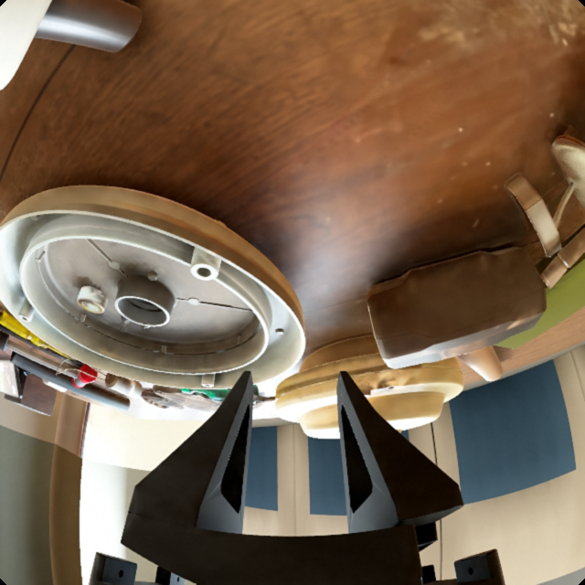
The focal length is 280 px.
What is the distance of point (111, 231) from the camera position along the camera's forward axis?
3.42 inches

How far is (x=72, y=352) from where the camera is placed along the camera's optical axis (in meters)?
0.18

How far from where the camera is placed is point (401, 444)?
7.1cm

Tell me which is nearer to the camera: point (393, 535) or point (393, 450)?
point (393, 535)

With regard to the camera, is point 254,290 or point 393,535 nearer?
point 393,535

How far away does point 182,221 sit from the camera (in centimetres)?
8.1

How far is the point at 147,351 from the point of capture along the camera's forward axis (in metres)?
0.21

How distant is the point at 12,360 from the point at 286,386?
1.369 feet

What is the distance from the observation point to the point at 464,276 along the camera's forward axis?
0.13 meters

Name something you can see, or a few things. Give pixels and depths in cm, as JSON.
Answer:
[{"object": "small bushing", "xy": [100, 301], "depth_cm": 15.4}, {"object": "bent metal bracket", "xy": [547, 239], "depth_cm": 8.7}]

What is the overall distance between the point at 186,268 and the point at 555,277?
7.13 inches

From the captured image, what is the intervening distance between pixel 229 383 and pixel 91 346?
11.7 centimetres

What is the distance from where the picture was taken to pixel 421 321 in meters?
0.13

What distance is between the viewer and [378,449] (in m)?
0.07

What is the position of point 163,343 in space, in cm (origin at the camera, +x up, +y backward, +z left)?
(-4.3, -21.8, 10.9)

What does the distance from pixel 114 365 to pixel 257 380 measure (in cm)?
12.8

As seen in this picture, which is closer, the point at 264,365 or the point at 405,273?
the point at 405,273

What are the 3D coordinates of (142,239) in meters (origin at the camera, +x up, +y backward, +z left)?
(0.019, -0.091, 0.054)
